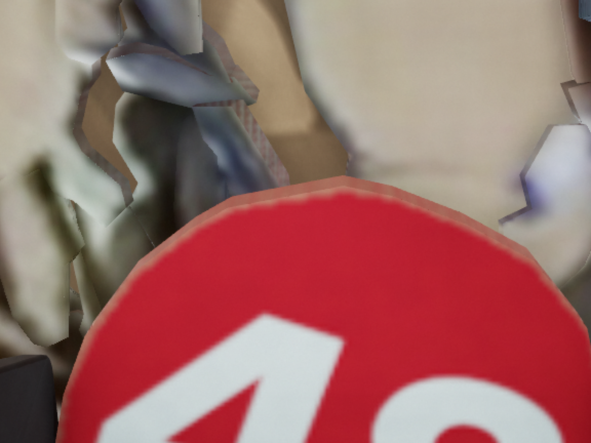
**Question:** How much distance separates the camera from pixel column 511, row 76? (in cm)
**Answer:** 12

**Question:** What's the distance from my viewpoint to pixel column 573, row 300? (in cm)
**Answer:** 12

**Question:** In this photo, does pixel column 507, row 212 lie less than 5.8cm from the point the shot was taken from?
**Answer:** no

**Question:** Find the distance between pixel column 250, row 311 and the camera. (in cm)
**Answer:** 9

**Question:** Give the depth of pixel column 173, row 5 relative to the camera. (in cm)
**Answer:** 10

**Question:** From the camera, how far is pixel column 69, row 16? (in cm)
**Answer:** 10

